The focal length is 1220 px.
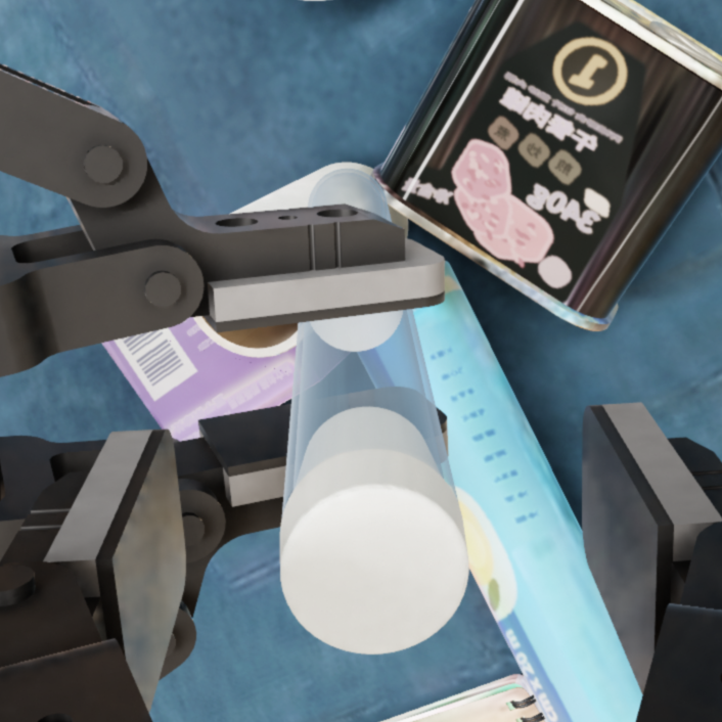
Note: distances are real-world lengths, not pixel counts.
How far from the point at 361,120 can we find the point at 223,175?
0.062 metres

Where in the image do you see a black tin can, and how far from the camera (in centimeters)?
(603, 133), 37.9 centimeters

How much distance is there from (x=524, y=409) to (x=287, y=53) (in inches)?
6.35

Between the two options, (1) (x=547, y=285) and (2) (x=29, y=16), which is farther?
(2) (x=29, y=16)

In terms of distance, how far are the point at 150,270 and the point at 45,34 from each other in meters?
0.347

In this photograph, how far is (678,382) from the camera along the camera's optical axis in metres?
0.448

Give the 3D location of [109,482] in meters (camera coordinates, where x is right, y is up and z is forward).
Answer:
(-0.027, -0.013, 0.135)

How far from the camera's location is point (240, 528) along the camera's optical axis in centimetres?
19.3

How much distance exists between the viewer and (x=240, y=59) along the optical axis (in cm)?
46.3

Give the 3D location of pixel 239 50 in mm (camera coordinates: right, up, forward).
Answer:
(-45, 116, 462)

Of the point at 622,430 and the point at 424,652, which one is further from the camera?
the point at 424,652

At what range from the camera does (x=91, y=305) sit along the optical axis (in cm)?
17.0

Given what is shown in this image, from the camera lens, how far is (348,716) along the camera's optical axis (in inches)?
21.41

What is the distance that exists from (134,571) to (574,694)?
35.5 cm

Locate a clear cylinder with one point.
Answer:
(382, 365)

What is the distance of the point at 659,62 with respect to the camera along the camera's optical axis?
36.8 centimetres

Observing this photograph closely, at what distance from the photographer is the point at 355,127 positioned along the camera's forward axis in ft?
1.498

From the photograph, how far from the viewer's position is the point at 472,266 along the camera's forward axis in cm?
45.9
